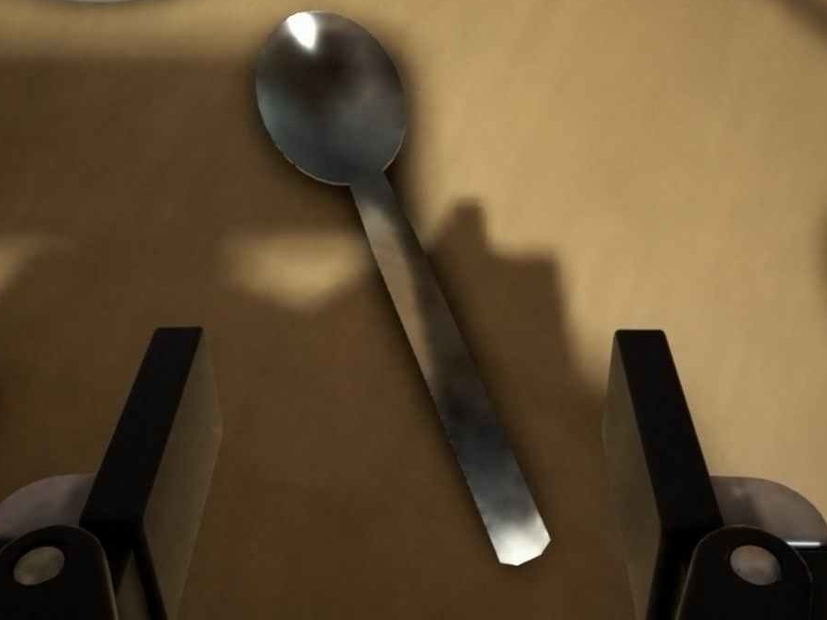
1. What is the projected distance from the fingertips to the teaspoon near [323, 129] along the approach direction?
10.3 cm ahead.
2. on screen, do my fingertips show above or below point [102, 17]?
In the photo, the fingertips are below point [102, 17].
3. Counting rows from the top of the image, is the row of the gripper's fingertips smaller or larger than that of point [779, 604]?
The row number is smaller for the gripper's fingertips.
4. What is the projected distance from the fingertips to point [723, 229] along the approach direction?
9.0 cm ahead.
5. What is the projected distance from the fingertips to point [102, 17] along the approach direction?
12.6 cm ahead.
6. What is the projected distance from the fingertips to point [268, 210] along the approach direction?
9.1 cm ahead.
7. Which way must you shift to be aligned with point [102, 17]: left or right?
It's left for point [102, 17].
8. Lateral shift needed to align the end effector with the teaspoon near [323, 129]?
Looks like 2.5 cm left.
